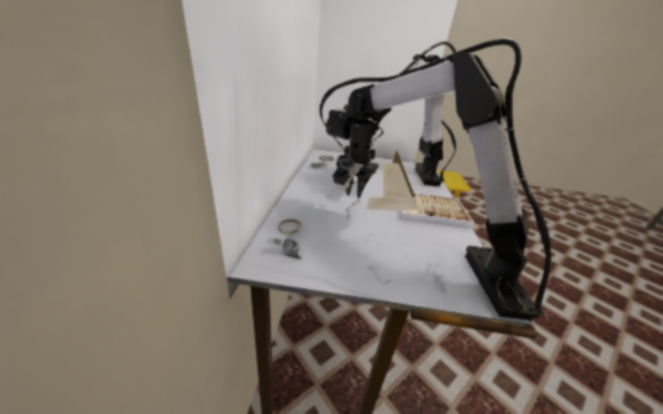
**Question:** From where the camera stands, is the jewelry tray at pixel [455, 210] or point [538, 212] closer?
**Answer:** Point [538, 212].

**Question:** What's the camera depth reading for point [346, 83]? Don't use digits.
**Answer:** Five hundred eighty-seven millimetres.

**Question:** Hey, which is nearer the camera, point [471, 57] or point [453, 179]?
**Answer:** Point [471, 57].

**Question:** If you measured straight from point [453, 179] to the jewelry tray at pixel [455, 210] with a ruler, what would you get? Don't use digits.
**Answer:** One thousand five hundred seventy-four millimetres.

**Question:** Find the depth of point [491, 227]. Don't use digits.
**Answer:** Five hundred nineteen millimetres.

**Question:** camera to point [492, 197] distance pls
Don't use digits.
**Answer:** Five hundred six millimetres.

